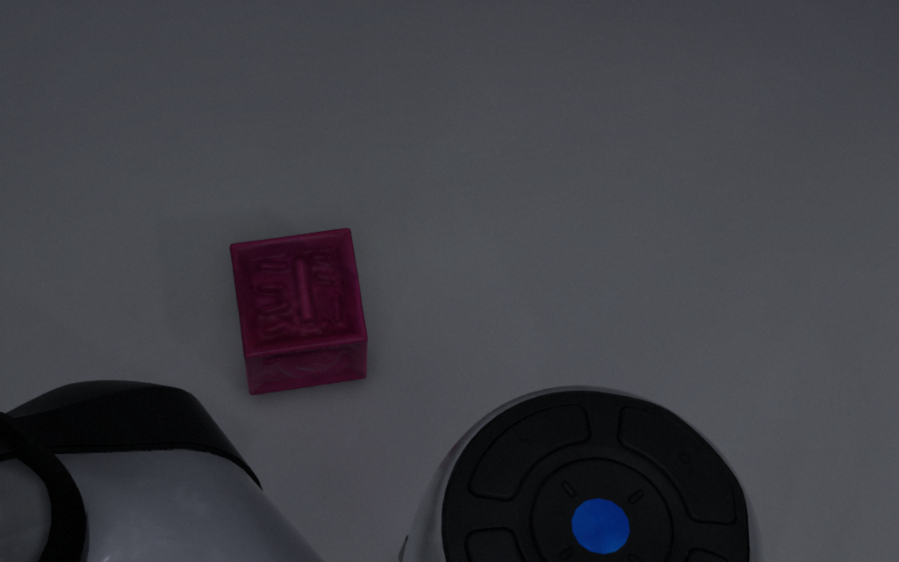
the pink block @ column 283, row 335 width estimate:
5.3 centimeters.
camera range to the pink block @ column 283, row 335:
85.8 centimeters.
